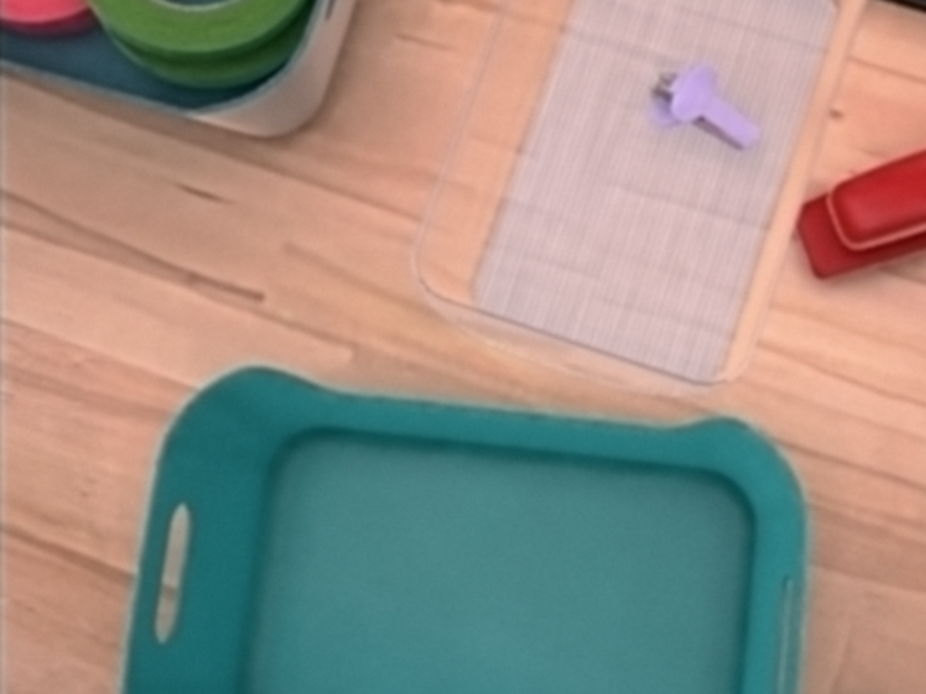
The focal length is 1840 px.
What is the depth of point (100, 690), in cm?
88.2
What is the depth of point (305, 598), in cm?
88.1
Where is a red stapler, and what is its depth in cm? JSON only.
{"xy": [913, 188], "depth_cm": 84.0}
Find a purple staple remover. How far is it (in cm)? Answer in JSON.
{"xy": [706, 107], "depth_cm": 88.3}
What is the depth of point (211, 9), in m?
0.886
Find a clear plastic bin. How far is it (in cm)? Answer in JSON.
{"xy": [617, 226], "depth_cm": 90.7}
